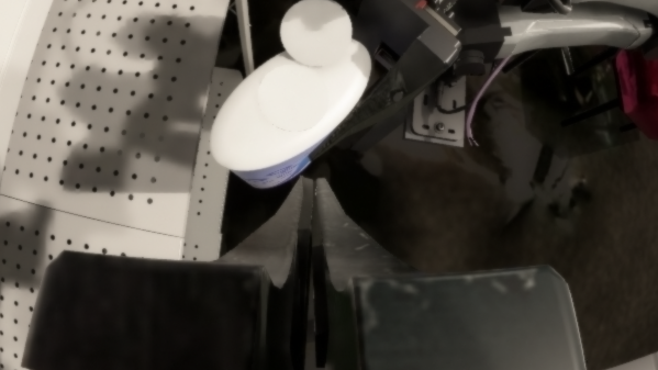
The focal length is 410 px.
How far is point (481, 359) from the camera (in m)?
0.03
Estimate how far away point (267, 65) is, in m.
0.22
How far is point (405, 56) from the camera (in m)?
0.21
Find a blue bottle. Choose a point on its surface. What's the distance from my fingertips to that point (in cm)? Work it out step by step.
Where the fingertips would meet: at (310, 175), depth ≈ 14.1 cm
Blue bottle: at (307, 86), depth ≈ 22.1 cm
Ahead = object depth - fingertip depth = 22.1 - 14.1 = 8.0 cm
Right of the fingertips ≈ -0.3 cm
Down from the fingertips ≈ -4.1 cm
Distance = √(ahead² + right² + down²) = √(8.0² + (-0.3)² + (-4.1)²) = 9.0 cm
